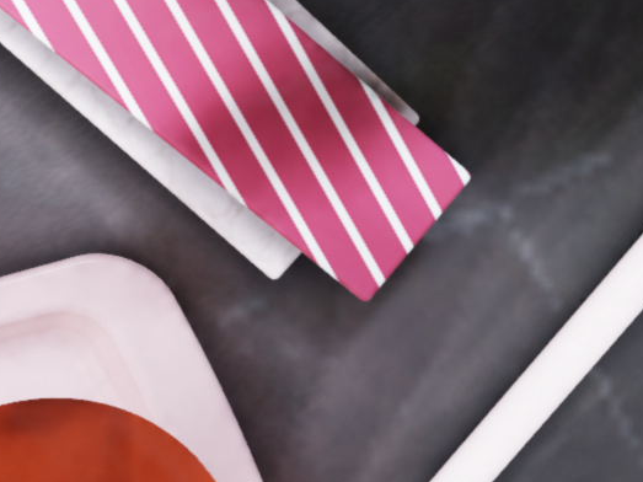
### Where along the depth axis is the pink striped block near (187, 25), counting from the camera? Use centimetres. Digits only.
17.2

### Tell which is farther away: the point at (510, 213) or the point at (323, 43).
point at (510, 213)

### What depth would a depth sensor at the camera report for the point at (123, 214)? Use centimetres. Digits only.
20.3

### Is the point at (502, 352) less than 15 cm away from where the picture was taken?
Nope.

